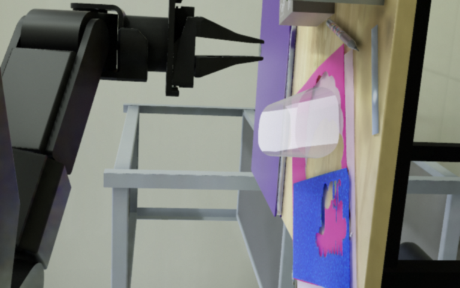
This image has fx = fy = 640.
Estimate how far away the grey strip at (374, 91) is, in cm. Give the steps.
Physical size ≈ 11.6 cm
Opposite edges: (374, 26), (375, 134)
Size in the image = √((375 − 374)² + (134 − 26)²) = 108 px
Distance from the camera = focal length × physical size / size in the image = 640 × 11.6 / 108 = 68.7 cm
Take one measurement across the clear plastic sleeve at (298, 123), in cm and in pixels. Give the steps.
Physical size ≈ 8.3 cm
Opposite edges: (298, 93), (298, 157)
Size in the image = 157 − 93 = 64 px
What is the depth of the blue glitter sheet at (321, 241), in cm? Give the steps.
Physical size ≈ 15.0 cm
Opposite edges: (321, 174), (321, 286)
Size in the image = 286 − 174 = 112 px
Distance from the camera = focal length × physical size / size in the image = 640 × 15.0 / 112 = 85.7 cm
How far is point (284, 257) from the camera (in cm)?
163.8
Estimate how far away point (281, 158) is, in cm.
112.9
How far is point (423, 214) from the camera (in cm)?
181.8
